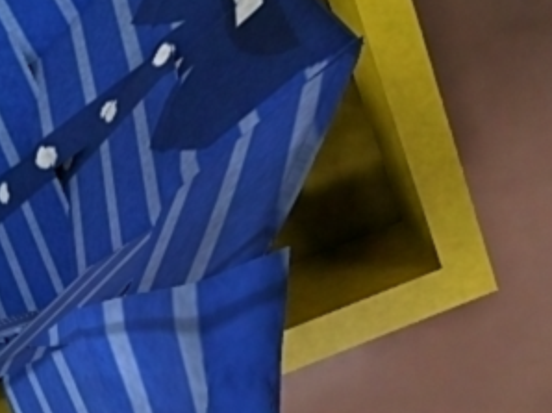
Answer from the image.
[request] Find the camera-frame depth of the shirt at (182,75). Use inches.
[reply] Around 10.3 inches.
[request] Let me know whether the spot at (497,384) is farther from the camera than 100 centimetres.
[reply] No.
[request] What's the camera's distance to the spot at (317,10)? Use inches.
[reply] Around 8.4 inches.
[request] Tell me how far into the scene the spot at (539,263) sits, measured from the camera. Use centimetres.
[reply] Around 43.3 centimetres.
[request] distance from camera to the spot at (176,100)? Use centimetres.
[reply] Around 25.5 centimetres.
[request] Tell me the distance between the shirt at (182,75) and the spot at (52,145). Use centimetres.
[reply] Around 7.9 centimetres.
